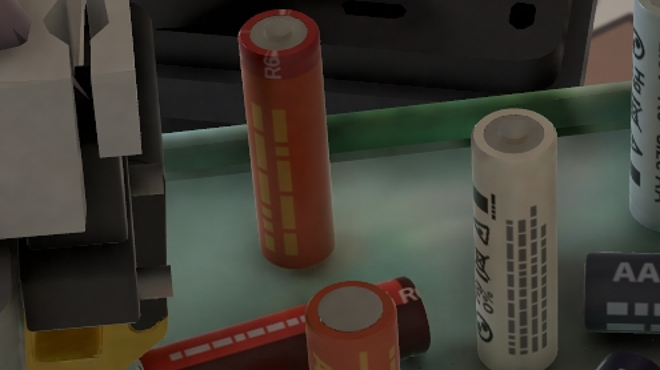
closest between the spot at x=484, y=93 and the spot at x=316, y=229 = spot at x=316, y=229
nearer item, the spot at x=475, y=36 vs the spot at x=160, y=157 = spot at x=160, y=157
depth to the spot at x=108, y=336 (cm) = 42.2
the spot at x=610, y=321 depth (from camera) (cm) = 44.9
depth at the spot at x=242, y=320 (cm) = 46.4
